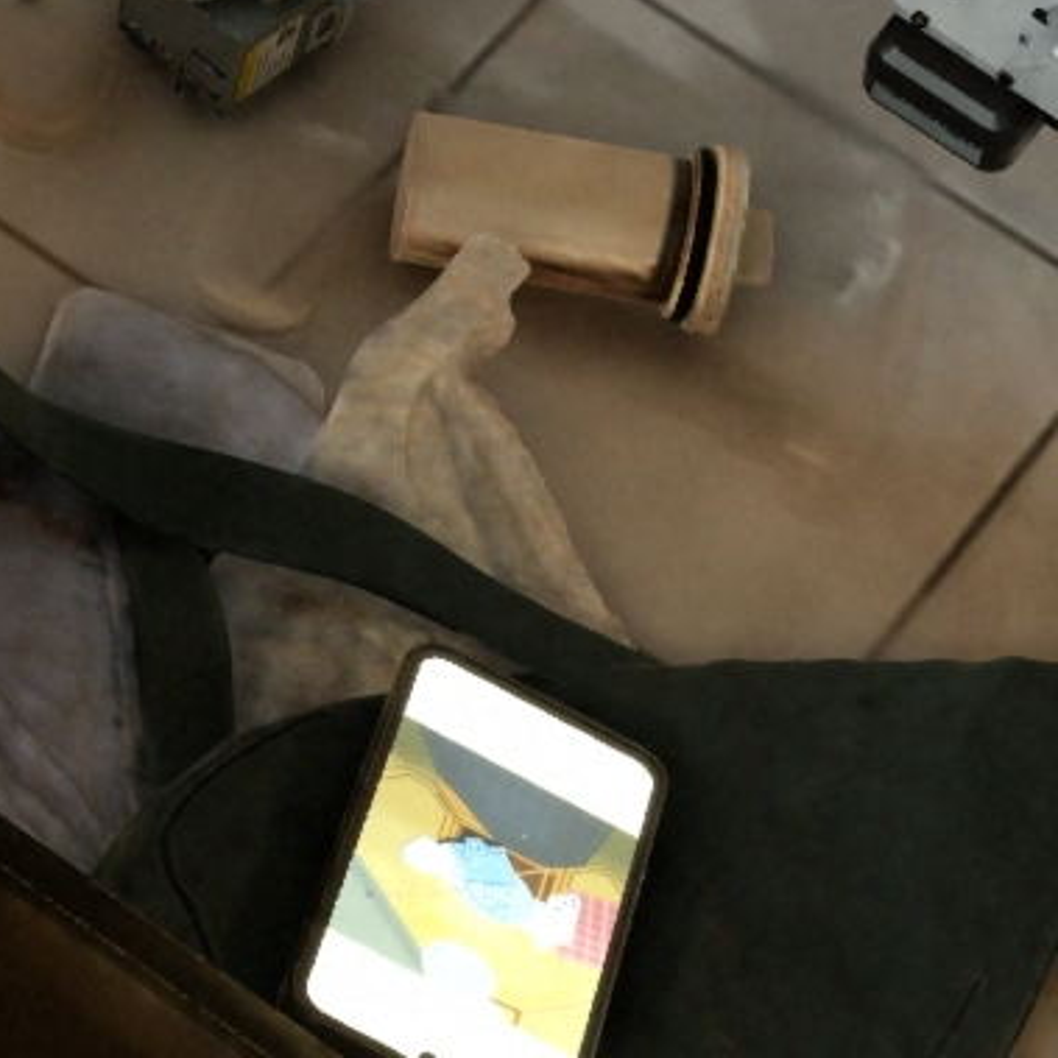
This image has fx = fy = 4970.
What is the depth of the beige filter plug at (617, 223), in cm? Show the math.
Actual size ≈ 11.2 cm
Edge pixels: (396, 187), (773, 249)
Size in pixels = √((773 - 396)² + (249 - 187)²) = 382 px
Distance from the camera = focal length × actual size / size in pixels = 4970 × 11.2 / 382 = 145.7 cm
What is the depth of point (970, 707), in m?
1.33
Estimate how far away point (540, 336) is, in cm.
142.5
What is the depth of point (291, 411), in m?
1.38
